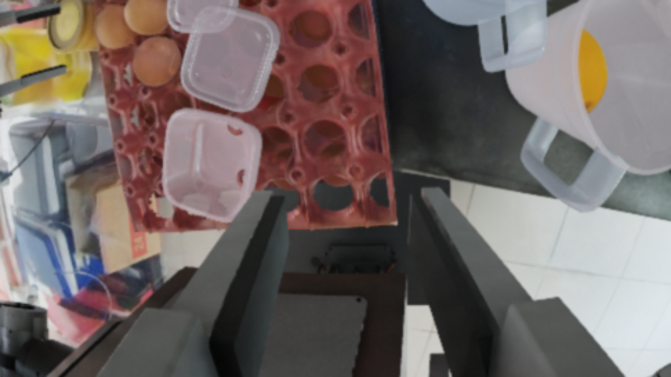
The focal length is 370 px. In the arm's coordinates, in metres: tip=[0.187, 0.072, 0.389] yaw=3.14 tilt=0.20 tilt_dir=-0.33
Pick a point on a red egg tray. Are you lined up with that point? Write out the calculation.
Red egg tray: at (289, 61)
Going straight down, the gripper lands at: (398, 104)
Gap right in the image ~ -0.079 m
Gap up in the image ~ 0.045 m
Image right, in the arm's axes = (cos(yaw), sin(yaw)) = (cos(3.14), sin(3.14)) = (-1.000, 0.002)
Image up, in the arm's axes = (-sin(yaw), cos(yaw)) = (-0.002, -1.000)
Move = gap right * image right + gap up * image up = -0.079 * (-1.000, 0.002) + 0.045 * (-0.002, -1.000) = (0.079, -0.045) m
Goal = tip + move = (0.187, 0.072) + (0.079, -0.045) = (0.266, 0.027) m
Length of the move = sqrt(0.079**2 + (-0.045)**2) = 0.091 m
Lined up (within 0.02 m)? 0.091 >= 0.02, so no
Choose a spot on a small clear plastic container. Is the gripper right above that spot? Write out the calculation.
Small clear plastic container: at (193, 171)
Going straight down, the gripper lands at: (398, 104)
Gap right in the image ~ -0.170 m
Gap up in the image ~ -0.043 m
Image right, in the arm's axes = (cos(yaw), sin(yaw)) = (cos(3.14), sin(3.14)) = (-1.000, 0.002)
Image up, in the arm's axes = (-sin(yaw), cos(yaw)) = (-0.002, -1.000)
Move = gap right * image right + gap up * image up = -0.170 * (-1.000, 0.002) + (-0.043) * (-0.002, -1.000) = (0.170, 0.043) m
Goal = tip + move = (0.187, 0.072) + (0.170, 0.043) = (0.357, 0.115) m
Length of the move = sqrt(0.170**2 + 0.043**2) = 0.175 m
Lined up (within 0.02 m)? 0.175 >= 0.02, so no
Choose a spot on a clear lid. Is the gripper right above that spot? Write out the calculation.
Clear lid: at (216, 69)
Going straight down, the gripper lands at: (398, 104)
Gap right in the image ~ -0.143 m
Gap up in the image ~ 0.043 m
Image right, in the arm's axes = (cos(yaw), sin(yaw)) = (cos(3.14), sin(3.14)) = (-1.000, 0.002)
Image up, in the arm's axes = (-sin(yaw), cos(yaw)) = (-0.002, -1.000)
Move = gap right * image right + gap up * image up = -0.143 * (-1.000, 0.002) + 0.043 * (-0.002, -1.000) = (0.143, -0.043) m
Goal = tip + move = (0.187, 0.072) + (0.143, -0.043) = (0.330, 0.029) m
Length of the move = sqrt(0.143**2 + (-0.043)**2) = 0.149 m
Lined up (within 0.02 m)? 0.149 >= 0.02, so no
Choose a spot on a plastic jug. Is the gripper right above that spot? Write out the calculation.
Plastic jug: at (588, 84)
Going straight down, the gripper lands at: (398, 104)
Gap right in the image ~ 0.209 m
Gap up in the image ~ 0.036 m
Image right, in the arm's axes = (cos(yaw), sin(yaw)) = (cos(3.14), sin(3.14)) = (-1.000, 0.002)
Image up, in the arm's axes = (-sin(yaw), cos(yaw)) = (-0.002, -1.000)
Move = gap right * image right + gap up * image up = 0.209 * (-1.000, 0.002) + 0.036 * (-0.002, -1.000) = (-0.209, -0.036) m
Goal = tip + move = (0.187, 0.072) + (-0.209, -0.036) = (-0.022, 0.036) m
Length of the move = sqrt((-0.209)**2 + (-0.036)**2) = 0.212 m
Lined up (within 0.02 m)? 0.212 >= 0.02, so no
